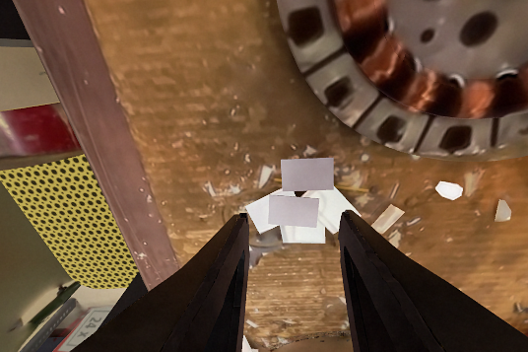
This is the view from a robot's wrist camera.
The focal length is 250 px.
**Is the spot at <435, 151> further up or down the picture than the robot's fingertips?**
up

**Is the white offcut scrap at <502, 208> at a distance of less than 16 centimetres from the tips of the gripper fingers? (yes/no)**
yes

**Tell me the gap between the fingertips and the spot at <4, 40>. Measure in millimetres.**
about 393 millimetres

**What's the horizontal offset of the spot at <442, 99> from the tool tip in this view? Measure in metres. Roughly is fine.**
0.05 metres right

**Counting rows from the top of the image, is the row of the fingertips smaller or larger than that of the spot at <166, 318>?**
smaller

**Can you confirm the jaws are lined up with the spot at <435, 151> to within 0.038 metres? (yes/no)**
no

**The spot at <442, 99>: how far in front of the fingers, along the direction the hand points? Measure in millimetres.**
about 12 millimetres

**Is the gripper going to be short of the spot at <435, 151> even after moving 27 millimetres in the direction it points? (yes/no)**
no

